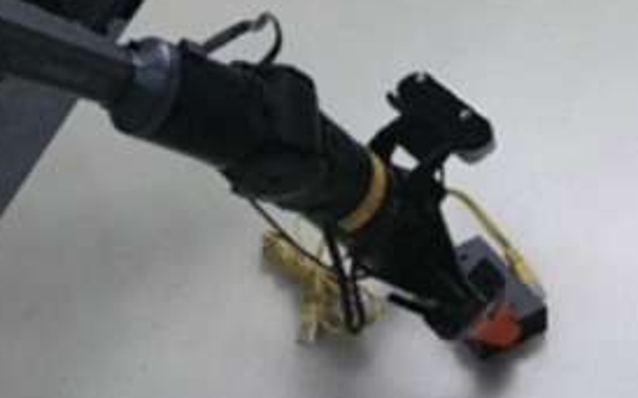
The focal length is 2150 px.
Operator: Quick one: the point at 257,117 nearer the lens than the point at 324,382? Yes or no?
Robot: Yes.
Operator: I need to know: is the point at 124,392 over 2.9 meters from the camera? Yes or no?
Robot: No.
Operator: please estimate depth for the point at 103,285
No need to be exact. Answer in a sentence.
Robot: The camera is separated from the point at 103,285 by 1.5 meters.
